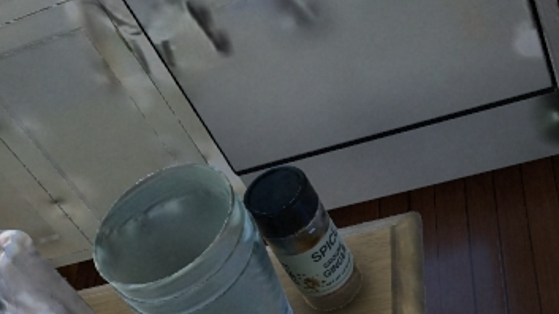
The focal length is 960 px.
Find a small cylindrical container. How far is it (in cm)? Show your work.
Pixel: (295, 206)
Opposite edges: (274, 255), (332, 222)
Size in the image = √((332 - 274)² + (255 - 222)²) = 67 px
Physical size ≈ 4.3 cm
Distance from the camera = focal length × physical size / size in the image = 960 × 4.3 / 67 = 61.6 cm
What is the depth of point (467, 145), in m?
1.796
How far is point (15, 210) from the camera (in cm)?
206.7
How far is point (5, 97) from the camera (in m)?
1.814
